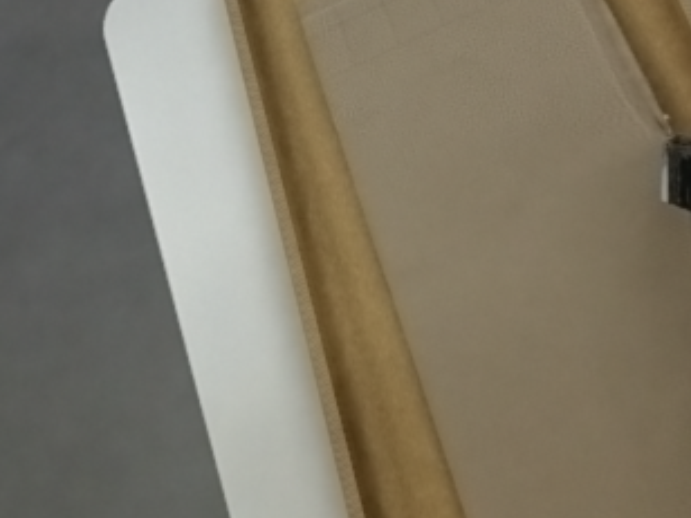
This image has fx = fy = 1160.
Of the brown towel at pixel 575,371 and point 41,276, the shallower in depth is the brown towel at pixel 575,371.
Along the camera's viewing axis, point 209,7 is 76.0 cm out.
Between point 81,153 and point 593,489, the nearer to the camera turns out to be point 593,489.
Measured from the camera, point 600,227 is 58.9 cm away.
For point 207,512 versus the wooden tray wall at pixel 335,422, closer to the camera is the wooden tray wall at pixel 335,422.
